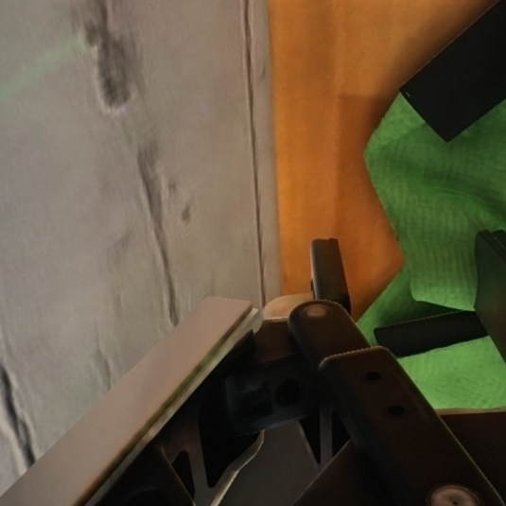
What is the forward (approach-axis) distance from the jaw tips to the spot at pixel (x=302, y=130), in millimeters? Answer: About 40 millimeters
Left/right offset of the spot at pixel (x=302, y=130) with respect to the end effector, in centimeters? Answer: 2.6 centimeters to the left
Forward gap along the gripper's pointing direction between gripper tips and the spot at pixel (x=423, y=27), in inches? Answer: About 0.9 inches
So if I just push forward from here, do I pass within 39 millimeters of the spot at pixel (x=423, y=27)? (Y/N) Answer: N
